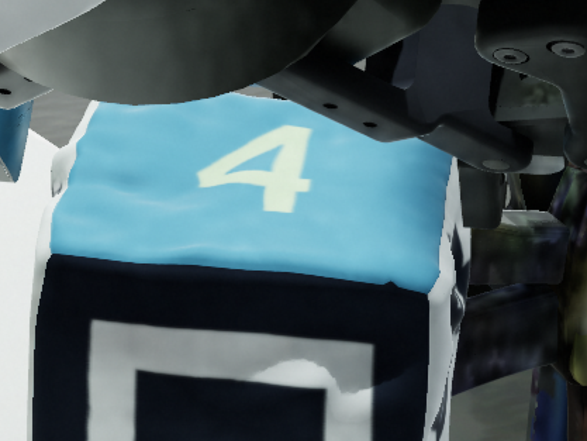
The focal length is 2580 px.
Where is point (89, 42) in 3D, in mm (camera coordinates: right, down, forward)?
(-28, -24, 349)

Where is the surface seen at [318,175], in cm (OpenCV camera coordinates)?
(0.5, -0.9, 51.6)

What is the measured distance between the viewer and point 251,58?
1.192 ft

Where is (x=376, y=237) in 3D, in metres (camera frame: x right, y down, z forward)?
(0.016, 0.003, 0.492)

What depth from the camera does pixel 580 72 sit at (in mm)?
396

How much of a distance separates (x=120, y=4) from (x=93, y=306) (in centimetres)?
15.7

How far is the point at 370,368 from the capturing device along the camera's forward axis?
0.48 m

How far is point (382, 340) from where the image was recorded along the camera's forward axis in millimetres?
484

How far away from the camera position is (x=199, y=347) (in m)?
0.48

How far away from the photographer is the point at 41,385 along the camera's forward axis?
49.5cm

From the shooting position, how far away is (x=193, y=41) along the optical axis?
35.0 centimetres

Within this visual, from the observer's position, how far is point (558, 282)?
0.71m

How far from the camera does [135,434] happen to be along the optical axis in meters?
0.49
